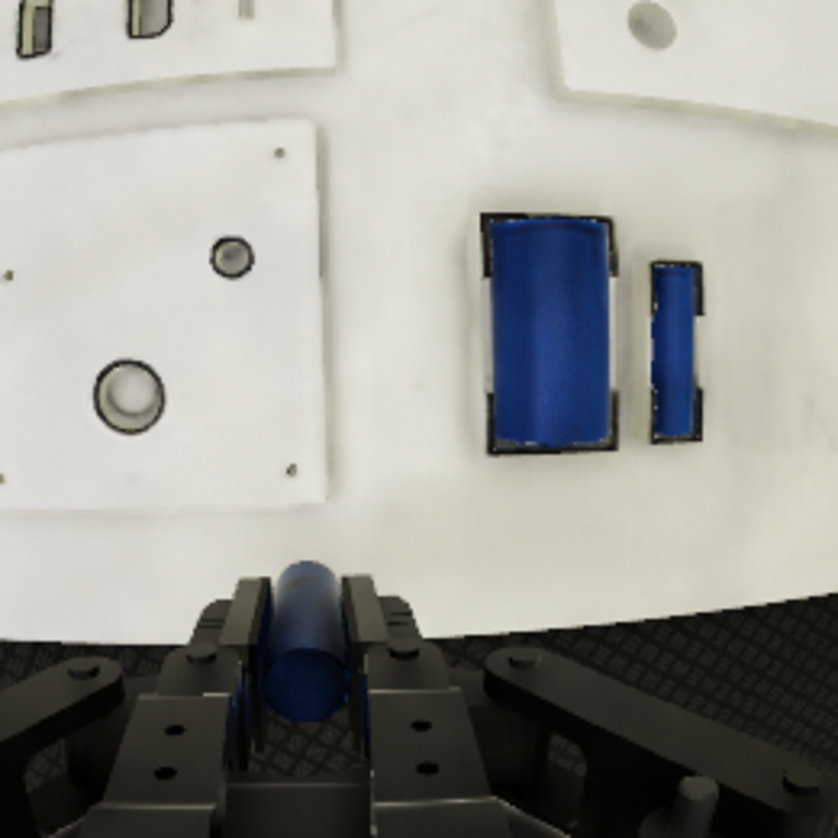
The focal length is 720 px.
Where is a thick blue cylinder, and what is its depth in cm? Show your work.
Location: (543, 262)
Edge pixels: (549, 219), (549, 447)
Span in the image = 447 - 219 = 228 px
Actual span ≈ 5.8 cm
Distance from the camera = focal length · actual span / span in the image = 720 · 5.8 / 228 = 18.3 cm
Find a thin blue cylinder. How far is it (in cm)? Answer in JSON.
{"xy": [675, 333], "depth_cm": 19.3}
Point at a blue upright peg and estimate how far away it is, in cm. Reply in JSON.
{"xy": [314, 672], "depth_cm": 12.4}
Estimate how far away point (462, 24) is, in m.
0.193
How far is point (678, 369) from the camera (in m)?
0.195
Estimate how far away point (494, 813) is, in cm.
5.9
